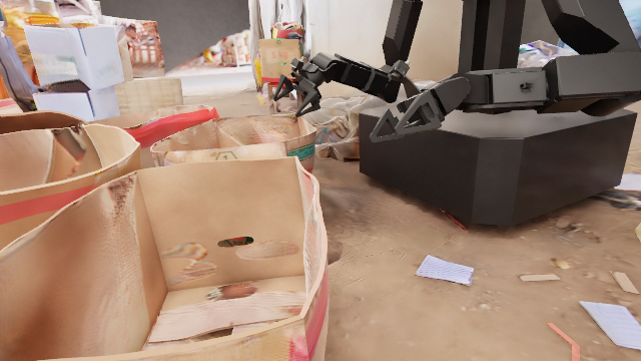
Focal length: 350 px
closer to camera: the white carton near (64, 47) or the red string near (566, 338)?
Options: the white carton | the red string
the red string
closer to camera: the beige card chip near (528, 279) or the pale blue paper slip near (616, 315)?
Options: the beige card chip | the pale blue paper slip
the pale blue paper slip
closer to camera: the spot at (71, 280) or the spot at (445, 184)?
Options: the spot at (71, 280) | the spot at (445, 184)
the spot at (71, 280)
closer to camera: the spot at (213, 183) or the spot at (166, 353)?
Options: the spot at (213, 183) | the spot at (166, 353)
the spot at (166, 353)
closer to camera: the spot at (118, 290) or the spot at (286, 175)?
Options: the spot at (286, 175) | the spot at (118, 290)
the spot at (118, 290)
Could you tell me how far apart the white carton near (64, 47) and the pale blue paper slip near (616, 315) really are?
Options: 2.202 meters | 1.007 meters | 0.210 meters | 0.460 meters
2.202 meters
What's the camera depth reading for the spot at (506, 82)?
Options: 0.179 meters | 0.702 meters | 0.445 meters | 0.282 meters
0.702 meters
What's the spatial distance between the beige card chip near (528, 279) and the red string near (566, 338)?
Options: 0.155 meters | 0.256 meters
0.155 meters
